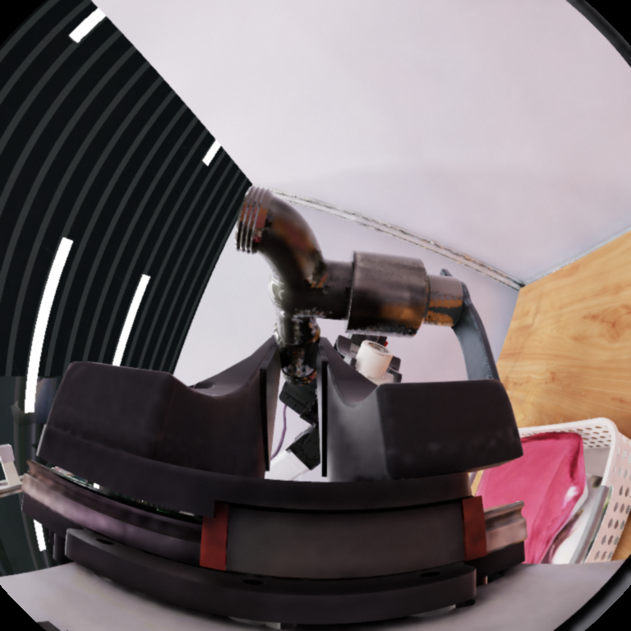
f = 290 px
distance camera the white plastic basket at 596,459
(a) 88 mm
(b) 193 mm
b

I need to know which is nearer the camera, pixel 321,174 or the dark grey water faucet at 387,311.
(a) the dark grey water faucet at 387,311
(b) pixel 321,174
a

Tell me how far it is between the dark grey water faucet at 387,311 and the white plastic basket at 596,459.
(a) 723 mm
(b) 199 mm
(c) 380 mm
c

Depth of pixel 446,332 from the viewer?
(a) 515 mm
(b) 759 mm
b

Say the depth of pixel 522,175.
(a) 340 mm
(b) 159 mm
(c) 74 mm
a

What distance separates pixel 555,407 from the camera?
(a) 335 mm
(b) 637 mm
a

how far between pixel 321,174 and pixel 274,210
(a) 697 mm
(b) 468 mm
a

